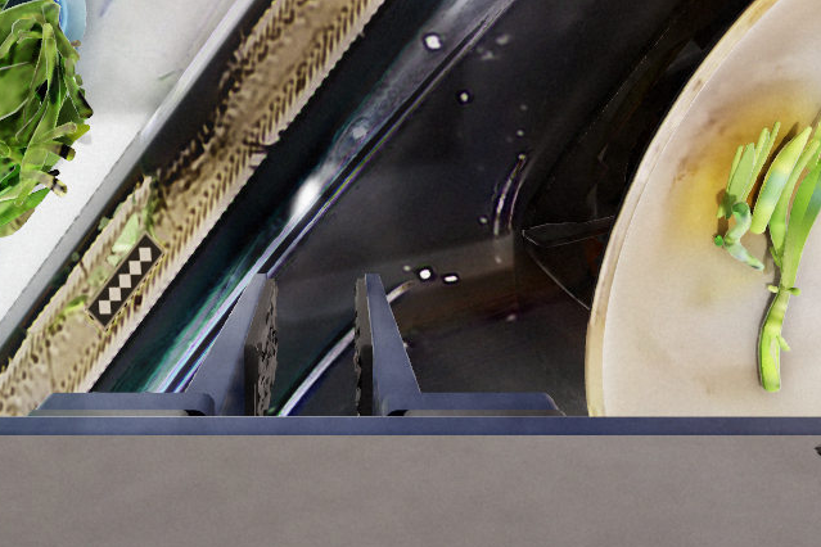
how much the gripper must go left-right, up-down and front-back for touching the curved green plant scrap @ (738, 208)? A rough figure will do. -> Estimate: 19 cm to the right, 0 cm up and 15 cm forward.
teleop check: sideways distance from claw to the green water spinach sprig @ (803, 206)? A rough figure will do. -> Should be 23 cm to the right.
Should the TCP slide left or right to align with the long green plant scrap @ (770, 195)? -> Easy: right.
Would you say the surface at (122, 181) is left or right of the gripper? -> Hmm, left.
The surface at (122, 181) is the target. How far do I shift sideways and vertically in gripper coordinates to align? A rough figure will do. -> Aligning the claw with the surface at (122, 181) in the tool frame takes 10 cm to the left and 1 cm up.
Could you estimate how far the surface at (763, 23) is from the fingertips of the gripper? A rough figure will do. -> 22 cm in a straight line.
